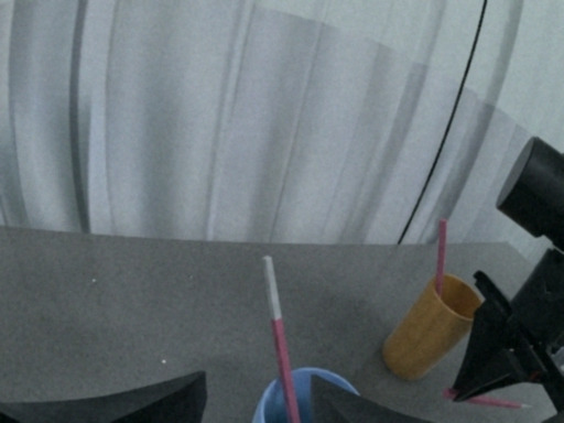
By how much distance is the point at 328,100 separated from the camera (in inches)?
16.83

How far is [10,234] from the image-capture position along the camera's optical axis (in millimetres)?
308

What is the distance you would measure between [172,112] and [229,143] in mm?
103

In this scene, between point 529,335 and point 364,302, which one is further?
point 364,302

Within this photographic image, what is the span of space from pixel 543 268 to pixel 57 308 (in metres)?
0.488

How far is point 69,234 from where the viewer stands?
14.34 inches

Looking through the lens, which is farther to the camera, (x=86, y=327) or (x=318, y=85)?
(x=318, y=85)

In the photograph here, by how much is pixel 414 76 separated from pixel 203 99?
15.55 inches

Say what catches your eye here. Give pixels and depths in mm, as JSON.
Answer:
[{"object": "brown wooden holder", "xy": [434, 332], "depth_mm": 260}, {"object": "stick", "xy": [288, 389], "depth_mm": 169}]

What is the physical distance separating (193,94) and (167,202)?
0.182 meters

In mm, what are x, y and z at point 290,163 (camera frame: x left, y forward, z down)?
(-14, 477, -82)

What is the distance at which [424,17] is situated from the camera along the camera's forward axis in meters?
0.400

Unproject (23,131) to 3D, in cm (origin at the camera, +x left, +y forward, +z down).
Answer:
(41.8, 30.4, -12.9)

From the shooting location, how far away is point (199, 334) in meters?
0.301

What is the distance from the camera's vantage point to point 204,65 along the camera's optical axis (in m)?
0.341

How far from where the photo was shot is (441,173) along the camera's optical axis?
0.580 meters

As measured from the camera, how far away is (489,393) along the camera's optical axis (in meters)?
0.280
